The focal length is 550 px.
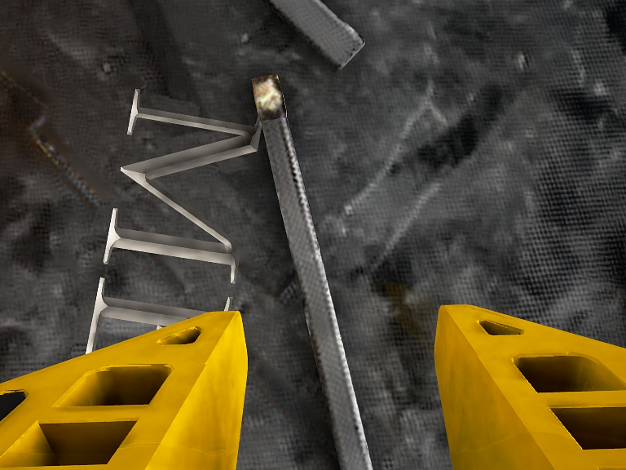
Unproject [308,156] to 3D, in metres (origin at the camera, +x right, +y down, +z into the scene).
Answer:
(-0.001, -0.020, 0.138)

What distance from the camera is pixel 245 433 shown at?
0.135m

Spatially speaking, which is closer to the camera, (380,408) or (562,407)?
(562,407)

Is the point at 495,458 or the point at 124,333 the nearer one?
the point at 495,458

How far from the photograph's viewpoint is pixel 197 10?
13.9cm

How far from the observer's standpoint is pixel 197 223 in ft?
0.450

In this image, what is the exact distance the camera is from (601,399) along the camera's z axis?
0.060m

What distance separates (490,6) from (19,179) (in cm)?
12.5

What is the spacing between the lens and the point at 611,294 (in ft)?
0.449

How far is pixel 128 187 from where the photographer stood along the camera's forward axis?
0.450 ft

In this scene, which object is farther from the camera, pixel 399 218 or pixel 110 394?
pixel 399 218

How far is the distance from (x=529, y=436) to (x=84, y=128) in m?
0.123

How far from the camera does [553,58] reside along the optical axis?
0.457ft

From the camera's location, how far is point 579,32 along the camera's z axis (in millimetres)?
140

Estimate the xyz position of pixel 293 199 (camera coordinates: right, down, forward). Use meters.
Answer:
(-0.005, -0.009, 0.134)

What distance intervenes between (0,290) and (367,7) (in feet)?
0.372

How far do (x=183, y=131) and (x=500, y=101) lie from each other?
8.0 cm

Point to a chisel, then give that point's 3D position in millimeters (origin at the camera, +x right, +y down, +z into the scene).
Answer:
[340,388], at (7, 37, 132)
